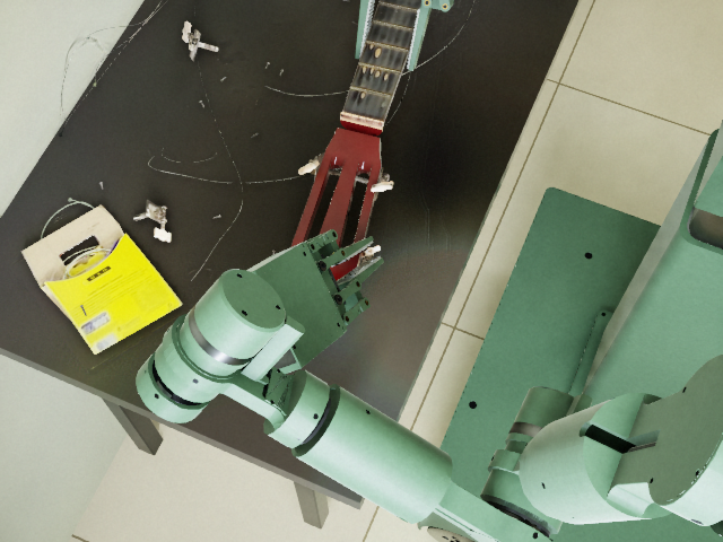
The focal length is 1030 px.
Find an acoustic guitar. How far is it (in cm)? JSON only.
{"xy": [346, 149], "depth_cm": 110.9}
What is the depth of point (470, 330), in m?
1.897
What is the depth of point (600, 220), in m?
1.633
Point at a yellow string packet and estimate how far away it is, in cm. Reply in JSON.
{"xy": [104, 294], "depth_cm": 111.1}
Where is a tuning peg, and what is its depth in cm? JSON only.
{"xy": [159, 212], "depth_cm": 114.4}
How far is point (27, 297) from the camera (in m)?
1.125
